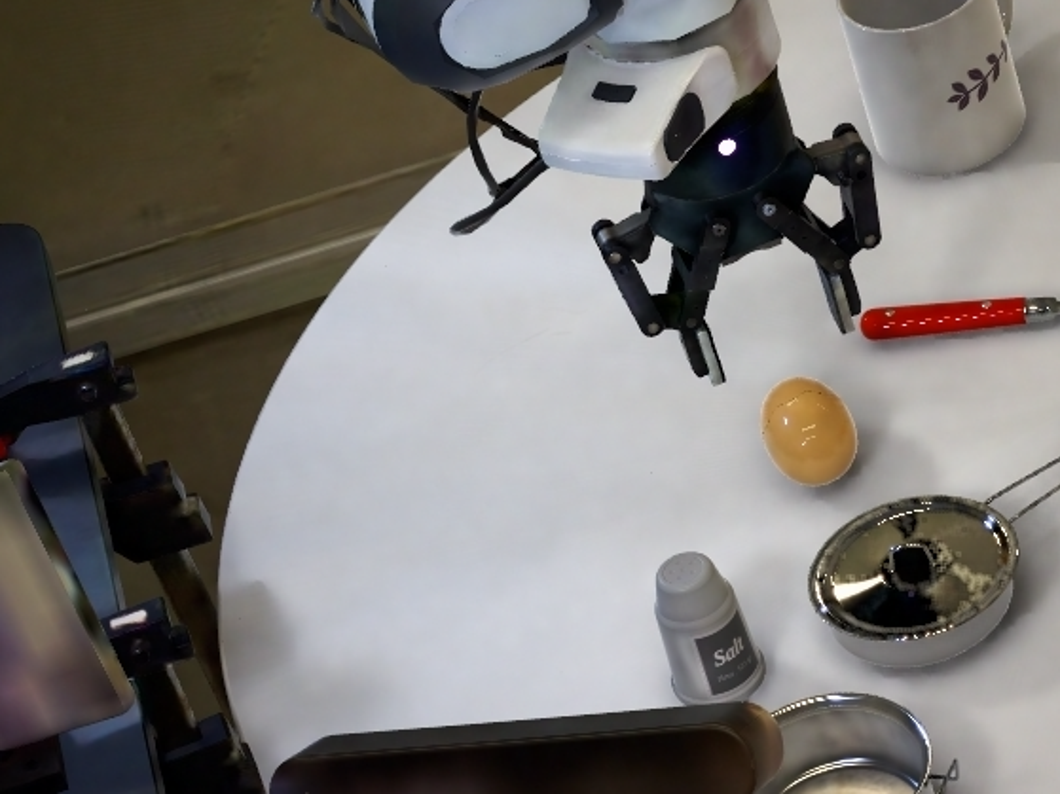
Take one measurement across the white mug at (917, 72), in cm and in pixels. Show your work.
True size ≈ 8.2 cm
Opposite edges: (857, 79), (1012, 62)
Apparent size = √((1012 − 857)² + (79 − 62)²) = 156 px
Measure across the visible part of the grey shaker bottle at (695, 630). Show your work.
True size ≈ 4.0 cm
Opposite edges: (662, 638), (745, 619)
Apparent size = √((745 − 662)² + (638 − 619)²) = 85 px
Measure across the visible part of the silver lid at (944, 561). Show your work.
True size ≈ 9.8 cm
Opposite edges: (815, 593), (1018, 543)
Apparent size = √((1018 − 815)² + (593 − 543)²) = 209 px
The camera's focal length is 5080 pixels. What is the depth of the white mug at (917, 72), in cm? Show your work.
Depth = focal length × true size ÷ apparent size = 5080 × 8.2 ÷ 156 = 267.0 cm
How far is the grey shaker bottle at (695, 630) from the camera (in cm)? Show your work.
Depth = focal length × true size ÷ apparent size = 5080 × 4.0 ÷ 85 = 239.1 cm
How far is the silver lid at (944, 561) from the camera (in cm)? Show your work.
Depth = focal length × true size ÷ apparent size = 5080 × 9.8 ÷ 209 = 238.2 cm
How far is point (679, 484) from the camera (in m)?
2.523
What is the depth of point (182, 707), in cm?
233.3
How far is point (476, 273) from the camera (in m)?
2.695
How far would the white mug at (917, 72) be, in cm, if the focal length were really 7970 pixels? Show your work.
Depth = focal length × true size ÷ apparent size = 7970 × 8.2 ÷ 156 = 418.9 cm
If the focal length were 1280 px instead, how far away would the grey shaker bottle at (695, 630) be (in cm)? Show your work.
Depth = focal length × true size ÷ apparent size = 1280 × 4.0 ÷ 85 = 60.2 cm
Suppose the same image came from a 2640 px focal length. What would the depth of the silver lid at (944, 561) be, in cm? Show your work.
Depth = focal length × true size ÷ apparent size = 2640 × 9.8 ÷ 209 = 123.8 cm
